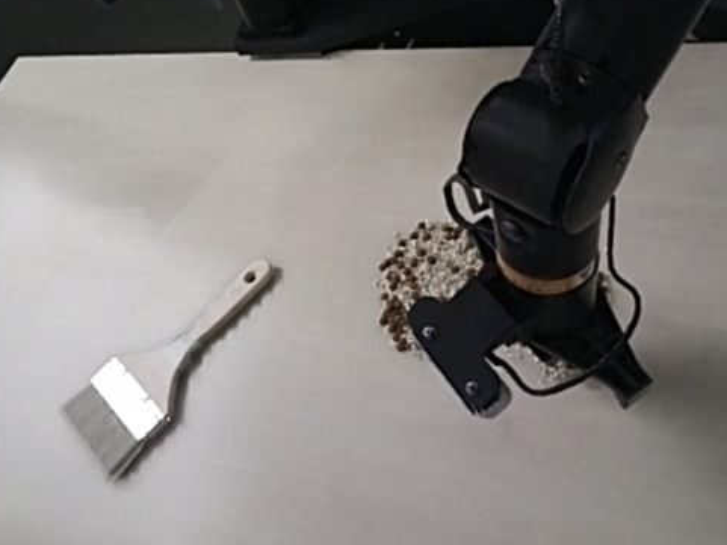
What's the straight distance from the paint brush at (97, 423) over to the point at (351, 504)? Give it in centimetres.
25.1 cm.
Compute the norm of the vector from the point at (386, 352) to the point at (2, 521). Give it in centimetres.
37.1 cm.
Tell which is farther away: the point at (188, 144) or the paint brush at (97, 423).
The point at (188, 144).
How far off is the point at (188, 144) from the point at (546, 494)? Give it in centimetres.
55.6 cm.
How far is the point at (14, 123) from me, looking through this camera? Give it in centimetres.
86.8 cm.
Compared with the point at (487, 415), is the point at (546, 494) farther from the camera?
Yes.
